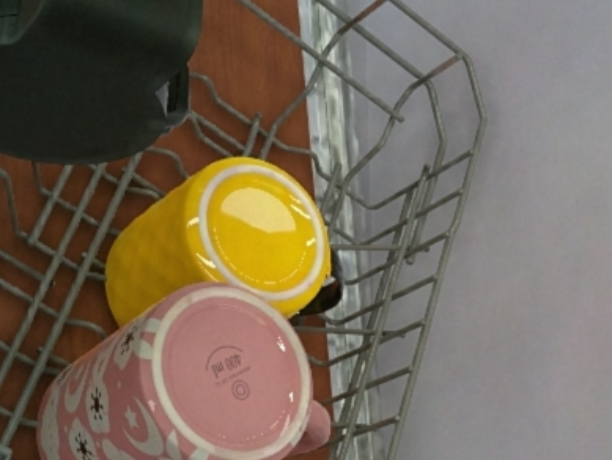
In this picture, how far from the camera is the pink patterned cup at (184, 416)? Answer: 48.8 cm
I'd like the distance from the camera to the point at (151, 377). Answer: 48.6 cm
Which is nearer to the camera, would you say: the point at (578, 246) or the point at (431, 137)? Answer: the point at (578, 246)
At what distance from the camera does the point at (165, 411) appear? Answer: 48.3 cm
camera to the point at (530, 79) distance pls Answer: 70.0 cm
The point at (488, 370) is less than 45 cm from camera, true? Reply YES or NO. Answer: NO
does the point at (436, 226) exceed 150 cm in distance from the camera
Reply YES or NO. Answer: NO
